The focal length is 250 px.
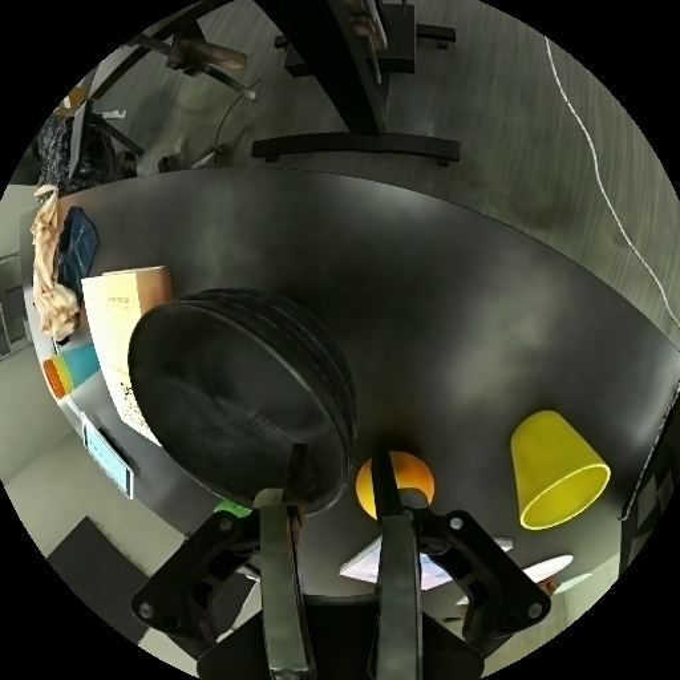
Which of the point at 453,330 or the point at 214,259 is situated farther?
the point at 214,259

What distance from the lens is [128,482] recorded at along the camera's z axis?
18.51 inches

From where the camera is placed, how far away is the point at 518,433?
0.553ft

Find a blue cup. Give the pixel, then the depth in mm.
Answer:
[81,357], 285 mm

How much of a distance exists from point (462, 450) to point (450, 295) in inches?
5.78

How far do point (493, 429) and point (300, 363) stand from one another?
189 mm

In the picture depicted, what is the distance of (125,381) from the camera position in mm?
251

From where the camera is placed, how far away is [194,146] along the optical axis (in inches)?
32.79

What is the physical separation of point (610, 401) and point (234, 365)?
35.8 centimetres

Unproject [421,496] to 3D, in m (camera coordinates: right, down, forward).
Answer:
(0.034, 0.065, 0.088)

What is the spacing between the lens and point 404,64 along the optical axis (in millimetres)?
435

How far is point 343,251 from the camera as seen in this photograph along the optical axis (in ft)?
0.558

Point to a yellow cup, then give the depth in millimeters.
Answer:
(569, 473), 95 millimeters

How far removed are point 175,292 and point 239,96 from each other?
3.921ft

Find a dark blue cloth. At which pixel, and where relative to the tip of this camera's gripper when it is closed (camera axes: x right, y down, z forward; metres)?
(80, 241), offset (-0.418, -0.219, 0.108)

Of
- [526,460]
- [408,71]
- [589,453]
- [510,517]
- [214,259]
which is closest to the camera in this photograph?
[589,453]

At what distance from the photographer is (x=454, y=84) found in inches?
20.41

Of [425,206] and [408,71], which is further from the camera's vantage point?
[408,71]

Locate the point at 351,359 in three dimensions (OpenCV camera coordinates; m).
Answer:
(0.009, 0.015, 0.198)

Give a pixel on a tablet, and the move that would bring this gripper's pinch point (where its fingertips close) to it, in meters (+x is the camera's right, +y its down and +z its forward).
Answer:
(104,448), offset (-0.691, 0.257, 0.341)

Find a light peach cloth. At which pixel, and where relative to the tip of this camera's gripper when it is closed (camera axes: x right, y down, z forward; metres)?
(64,320), offset (-0.519, -0.096, 0.149)

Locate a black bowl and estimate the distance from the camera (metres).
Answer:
(195, 363), 0.182 metres

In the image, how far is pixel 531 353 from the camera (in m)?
0.158
